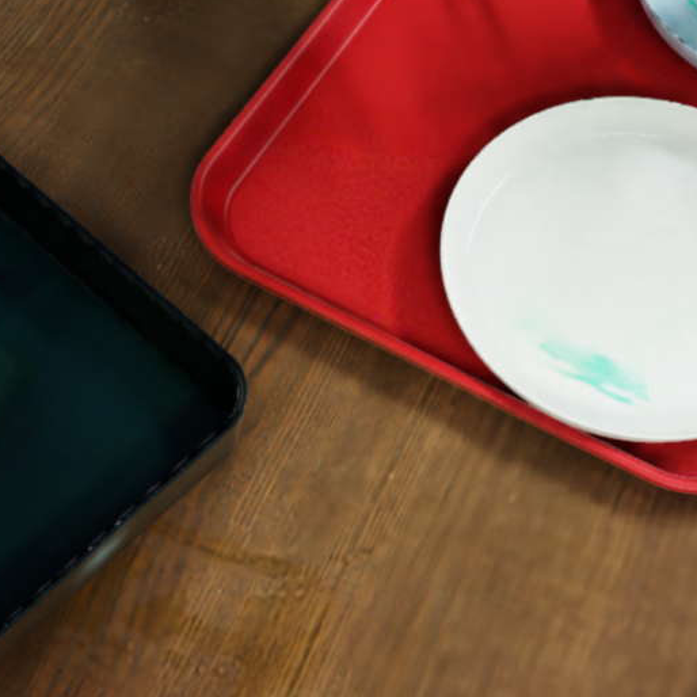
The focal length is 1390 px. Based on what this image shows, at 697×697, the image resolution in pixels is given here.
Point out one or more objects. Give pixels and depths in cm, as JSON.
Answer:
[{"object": "white plate", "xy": [595, 309], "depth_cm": 63.4}]

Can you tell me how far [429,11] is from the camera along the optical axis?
0.727 metres

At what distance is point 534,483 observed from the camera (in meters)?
0.600

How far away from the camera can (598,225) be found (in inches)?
25.84

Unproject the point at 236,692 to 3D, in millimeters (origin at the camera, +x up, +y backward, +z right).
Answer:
(-136, -559, -44)

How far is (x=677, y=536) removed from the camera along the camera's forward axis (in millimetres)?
588

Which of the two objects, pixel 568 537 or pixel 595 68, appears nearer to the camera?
pixel 568 537

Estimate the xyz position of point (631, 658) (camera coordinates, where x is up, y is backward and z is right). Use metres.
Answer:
(-0.125, -0.563, 0.114)

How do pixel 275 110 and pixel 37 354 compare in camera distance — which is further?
pixel 275 110

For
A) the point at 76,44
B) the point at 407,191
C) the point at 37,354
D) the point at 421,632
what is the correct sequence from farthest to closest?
1. the point at 76,44
2. the point at 407,191
3. the point at 37,354
4. the point at 421,632

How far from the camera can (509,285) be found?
0.641m

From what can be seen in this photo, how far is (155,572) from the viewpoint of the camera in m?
0.583

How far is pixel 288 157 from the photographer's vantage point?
0.681 metres

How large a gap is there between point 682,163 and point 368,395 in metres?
0.198

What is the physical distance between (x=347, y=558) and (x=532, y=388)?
0.111m

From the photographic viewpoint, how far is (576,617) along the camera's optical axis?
57.2 centimetres

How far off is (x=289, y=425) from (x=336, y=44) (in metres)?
0.214

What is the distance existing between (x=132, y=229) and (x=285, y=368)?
0.345 ft
